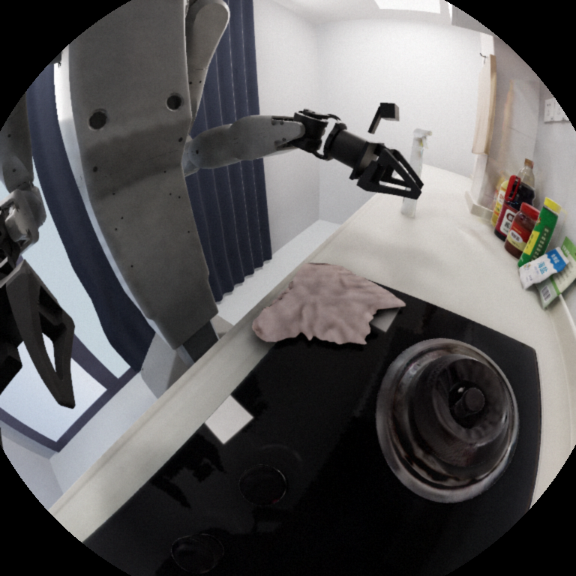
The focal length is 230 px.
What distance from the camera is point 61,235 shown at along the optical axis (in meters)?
0.588

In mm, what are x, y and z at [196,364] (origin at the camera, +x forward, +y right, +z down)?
(255, -114, 96)

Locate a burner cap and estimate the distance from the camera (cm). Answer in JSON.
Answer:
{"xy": [464, 431], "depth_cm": 14.0}

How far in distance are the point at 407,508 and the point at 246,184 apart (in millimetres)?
1668

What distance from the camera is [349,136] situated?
28.8 cm

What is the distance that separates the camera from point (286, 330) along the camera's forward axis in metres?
0.274

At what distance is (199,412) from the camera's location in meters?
0.211

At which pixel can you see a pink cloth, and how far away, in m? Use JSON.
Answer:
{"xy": [312, 310], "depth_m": 0.285}

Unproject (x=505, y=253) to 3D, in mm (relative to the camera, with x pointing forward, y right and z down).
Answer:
(441, 640, -103)

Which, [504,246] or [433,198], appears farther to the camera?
[433,198]

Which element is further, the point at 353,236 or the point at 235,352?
the point at 353,236

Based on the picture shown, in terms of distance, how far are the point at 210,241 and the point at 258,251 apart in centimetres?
50.7

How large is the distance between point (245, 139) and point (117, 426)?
150.8 cm

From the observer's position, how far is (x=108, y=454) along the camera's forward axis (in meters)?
0.149

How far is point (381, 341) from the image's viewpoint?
10.58 inches

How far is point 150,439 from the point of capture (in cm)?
17.8

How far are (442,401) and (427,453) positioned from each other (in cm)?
5.6

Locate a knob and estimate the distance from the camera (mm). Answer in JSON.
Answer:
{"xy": [260, 483], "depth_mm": 128}

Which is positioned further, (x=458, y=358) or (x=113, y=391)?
(x=113, y=391)

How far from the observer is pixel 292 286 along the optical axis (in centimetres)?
32.5
